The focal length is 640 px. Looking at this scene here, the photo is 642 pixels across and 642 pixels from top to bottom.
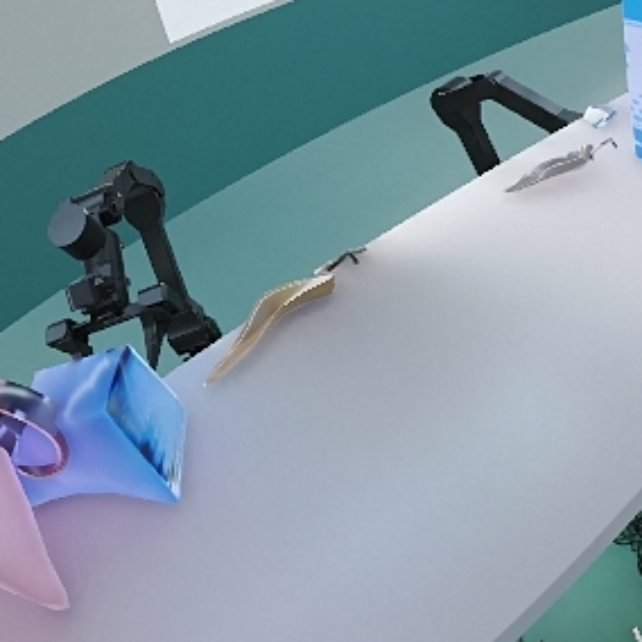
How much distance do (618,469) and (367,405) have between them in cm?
15.4

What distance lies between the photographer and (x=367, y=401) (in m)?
0.385

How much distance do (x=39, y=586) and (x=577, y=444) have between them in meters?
0.294

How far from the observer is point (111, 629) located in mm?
306

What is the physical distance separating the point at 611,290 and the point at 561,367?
8.1 centimetres

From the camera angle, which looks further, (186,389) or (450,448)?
(186,389)

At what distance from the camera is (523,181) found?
0.517 metres

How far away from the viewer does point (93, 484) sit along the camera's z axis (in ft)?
1.265

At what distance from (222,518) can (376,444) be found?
0.097 metres

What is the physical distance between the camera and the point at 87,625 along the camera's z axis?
31.3 centimetres

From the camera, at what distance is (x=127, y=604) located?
317 mm

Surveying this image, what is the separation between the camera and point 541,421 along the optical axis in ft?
1.072

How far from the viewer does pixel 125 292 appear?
0.827 meters

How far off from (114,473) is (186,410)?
0.082 meters

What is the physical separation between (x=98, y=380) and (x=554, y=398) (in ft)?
0.853

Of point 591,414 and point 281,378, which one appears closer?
point 591,414

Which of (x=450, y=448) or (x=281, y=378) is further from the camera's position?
(x=281, y=378)

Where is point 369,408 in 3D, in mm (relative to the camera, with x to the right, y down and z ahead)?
(29, 52, 380)

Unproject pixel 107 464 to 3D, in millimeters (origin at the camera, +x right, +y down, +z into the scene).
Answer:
(-129, 83, 361)

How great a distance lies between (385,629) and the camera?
10.29 inches

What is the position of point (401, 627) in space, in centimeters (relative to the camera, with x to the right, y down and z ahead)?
(3.3, 13.6, 26.0)
